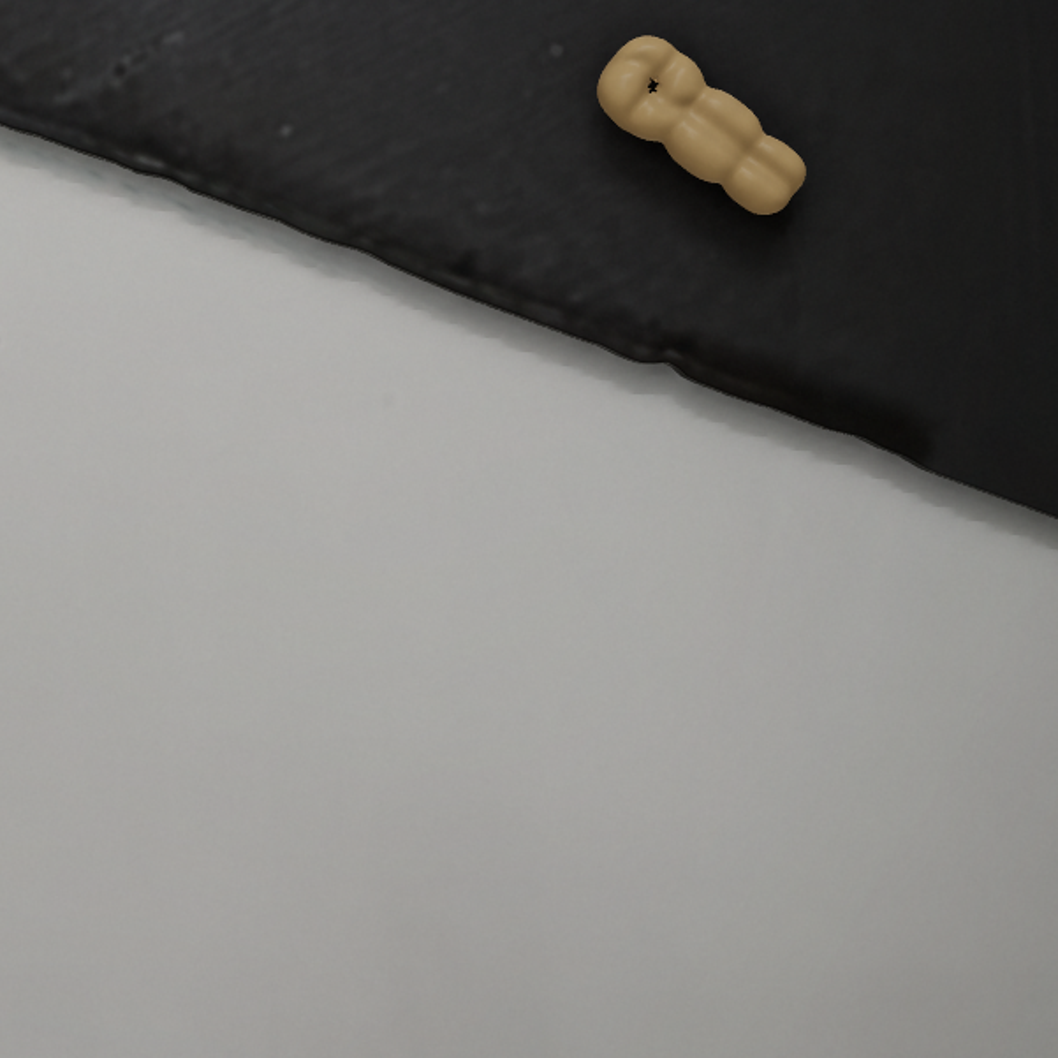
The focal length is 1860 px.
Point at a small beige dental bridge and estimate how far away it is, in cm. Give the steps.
Position in the image: (710, 139)
Edges: (610, 59), (791, 195)
Span in the image = sqrt((791 - 610)^2 + (195 - 59)^2) = 226 px
Real span: about 2.5 cm
Depth = focal length * real span / span in the image = 1860 * 2.5 / 226 = 20.6 cm
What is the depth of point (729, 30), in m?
0.210
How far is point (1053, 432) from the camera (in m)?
0.213
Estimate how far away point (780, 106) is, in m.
0.211
